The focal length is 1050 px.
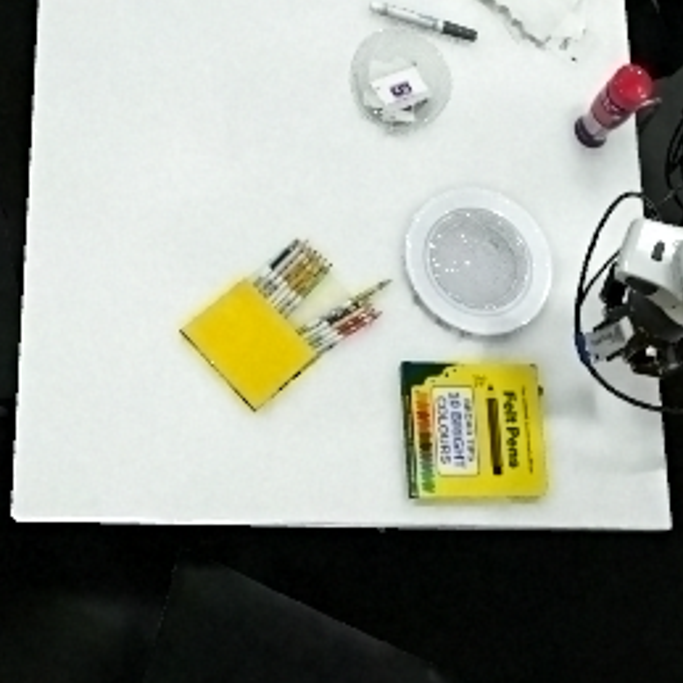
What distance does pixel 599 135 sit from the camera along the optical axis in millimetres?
1362

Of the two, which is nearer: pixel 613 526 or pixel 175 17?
pixel 613 526

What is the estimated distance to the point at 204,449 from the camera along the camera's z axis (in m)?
1.147

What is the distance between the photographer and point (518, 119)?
1.379 m

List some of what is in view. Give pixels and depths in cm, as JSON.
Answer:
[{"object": "white plate", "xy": [444, 204], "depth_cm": 130.2}, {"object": "clear glass bowl", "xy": [367, 51], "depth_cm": 131.9}]

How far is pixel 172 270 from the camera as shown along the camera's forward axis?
47.47 inches

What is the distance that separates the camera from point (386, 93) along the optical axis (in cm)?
130.7

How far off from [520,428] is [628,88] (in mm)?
427

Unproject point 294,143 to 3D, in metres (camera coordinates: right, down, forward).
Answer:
(-0.055, -0.232, 1.292)

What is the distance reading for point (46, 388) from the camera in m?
1.131

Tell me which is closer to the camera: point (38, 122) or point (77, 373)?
point (77, 373)

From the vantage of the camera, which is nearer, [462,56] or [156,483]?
[156,483]

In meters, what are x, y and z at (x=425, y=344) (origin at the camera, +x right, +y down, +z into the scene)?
(0.100, 0.003, 1.248)

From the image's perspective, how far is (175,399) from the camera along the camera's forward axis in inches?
45.59

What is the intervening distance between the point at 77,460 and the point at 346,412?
11.70 inches

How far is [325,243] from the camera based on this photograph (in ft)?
4.133

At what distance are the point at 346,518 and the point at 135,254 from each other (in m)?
0.374

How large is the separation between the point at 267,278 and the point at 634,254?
0.421m
